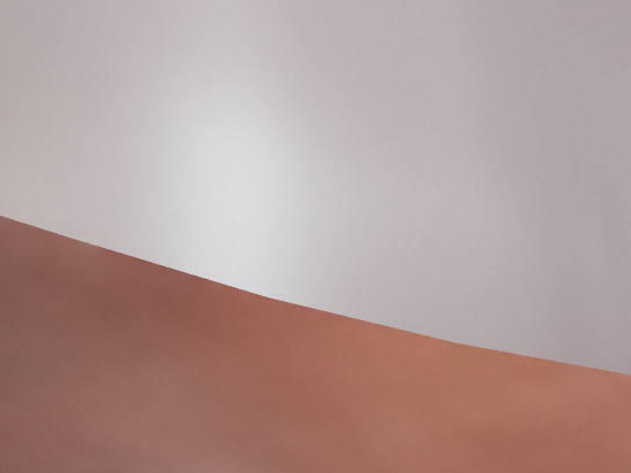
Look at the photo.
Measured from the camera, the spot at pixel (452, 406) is 6 centimeters away.
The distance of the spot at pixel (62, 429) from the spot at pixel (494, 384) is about 2 centimeters.
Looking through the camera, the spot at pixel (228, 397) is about 6 centimeters away.
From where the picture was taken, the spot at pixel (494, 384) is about 6 centimeters away.
